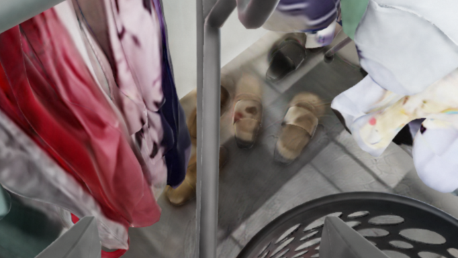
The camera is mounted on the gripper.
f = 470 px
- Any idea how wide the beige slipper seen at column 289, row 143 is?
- 83 millimeters
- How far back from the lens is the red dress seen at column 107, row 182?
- Close to 587 millimeters.
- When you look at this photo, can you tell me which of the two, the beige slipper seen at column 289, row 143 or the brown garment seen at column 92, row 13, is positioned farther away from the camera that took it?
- The beige slipper sits farther back.
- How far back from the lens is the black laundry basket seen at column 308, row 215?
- 650 millimeters from the camera.
